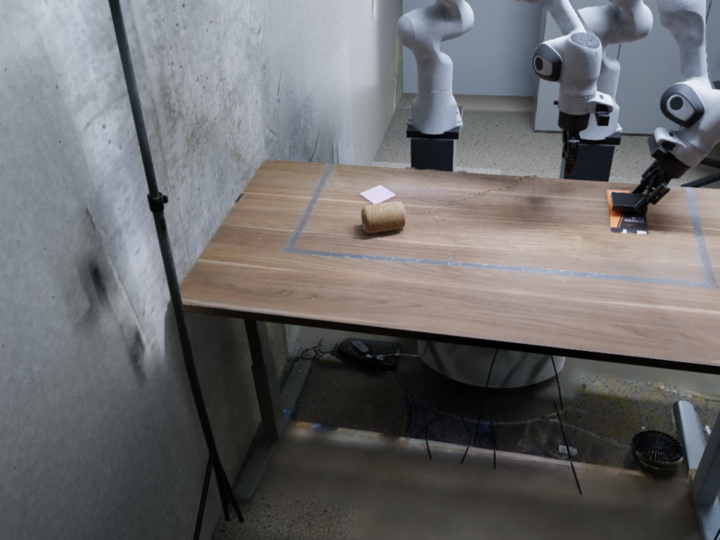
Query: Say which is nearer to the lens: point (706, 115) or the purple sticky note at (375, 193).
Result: point (706, 115)
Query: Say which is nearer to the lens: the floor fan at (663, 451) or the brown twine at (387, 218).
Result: brown twine
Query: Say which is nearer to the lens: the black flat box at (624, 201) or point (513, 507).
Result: black flat box at (624, 201)
